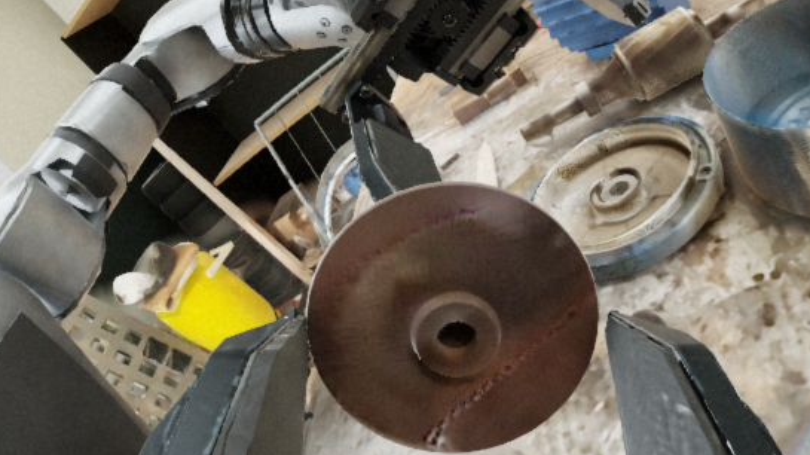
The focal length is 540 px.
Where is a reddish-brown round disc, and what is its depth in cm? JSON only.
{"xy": [461, 283], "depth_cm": 10.3}
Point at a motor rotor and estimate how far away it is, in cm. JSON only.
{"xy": [675, 36], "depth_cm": 28.0}
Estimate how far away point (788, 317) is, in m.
0.171
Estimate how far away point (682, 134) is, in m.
0.250
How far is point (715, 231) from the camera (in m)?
0.223
